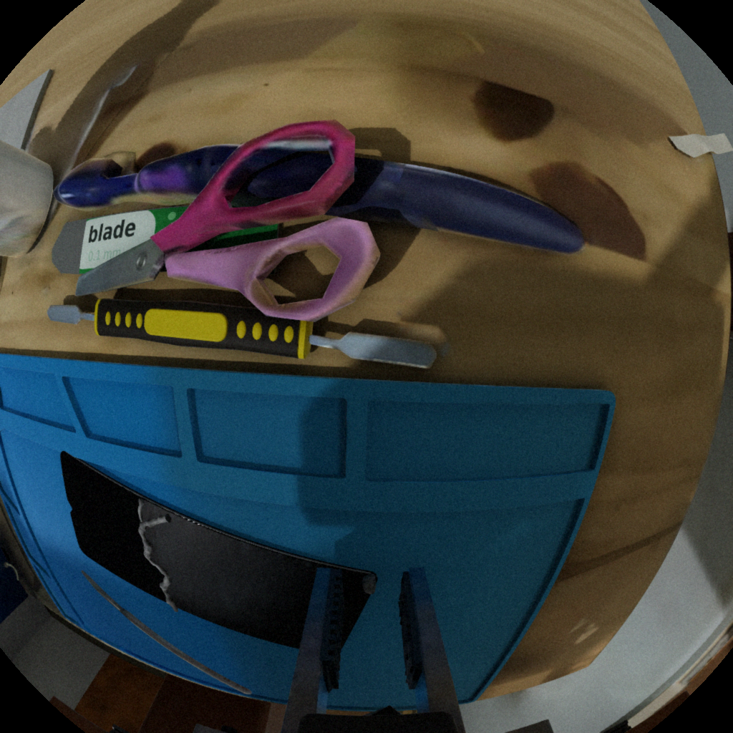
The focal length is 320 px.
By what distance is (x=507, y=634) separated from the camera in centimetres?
12.5

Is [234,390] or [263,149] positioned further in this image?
[234,390]

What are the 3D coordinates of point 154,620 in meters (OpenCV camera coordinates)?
(-0.136, 0.163, 0.125)

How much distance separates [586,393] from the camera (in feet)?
0.33

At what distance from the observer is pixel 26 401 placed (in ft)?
0.34

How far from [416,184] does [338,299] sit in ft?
0.13

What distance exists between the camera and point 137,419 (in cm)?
10.3

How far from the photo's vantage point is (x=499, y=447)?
105 millimetres

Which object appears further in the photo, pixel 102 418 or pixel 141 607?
pixel 141 607

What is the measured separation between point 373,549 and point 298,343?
8.4 centimetres

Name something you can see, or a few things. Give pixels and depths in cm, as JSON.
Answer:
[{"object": "pink scissors", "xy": [250, 260], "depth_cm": 7.9}, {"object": "black phone screen", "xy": [154, 537], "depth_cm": 10.9}]

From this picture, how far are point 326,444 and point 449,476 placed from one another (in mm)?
45

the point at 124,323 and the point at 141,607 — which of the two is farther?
the point at 141,607

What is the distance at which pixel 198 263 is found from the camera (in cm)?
8.3

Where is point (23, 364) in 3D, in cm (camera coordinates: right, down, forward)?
(-17.8, -0.1, 9.6)

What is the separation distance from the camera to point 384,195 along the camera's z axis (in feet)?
0.27

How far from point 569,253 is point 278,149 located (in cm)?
10.0

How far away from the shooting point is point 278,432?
10.3 cm
